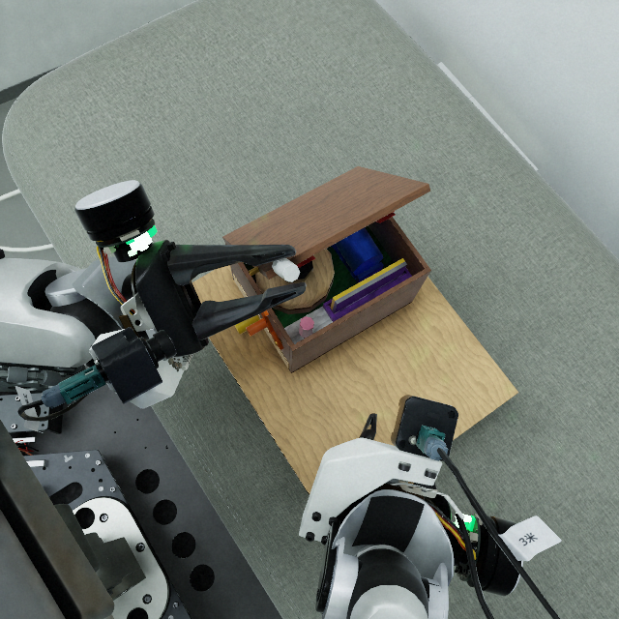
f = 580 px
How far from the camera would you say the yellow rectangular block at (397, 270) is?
486mm
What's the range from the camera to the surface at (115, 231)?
351mm
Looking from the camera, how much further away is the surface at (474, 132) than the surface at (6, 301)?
364mm
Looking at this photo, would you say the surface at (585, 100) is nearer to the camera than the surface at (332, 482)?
no
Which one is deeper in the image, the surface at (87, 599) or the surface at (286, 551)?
the surface at (286, 551)
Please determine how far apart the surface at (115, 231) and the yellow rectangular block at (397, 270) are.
234mm
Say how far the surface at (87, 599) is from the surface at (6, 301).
219mm
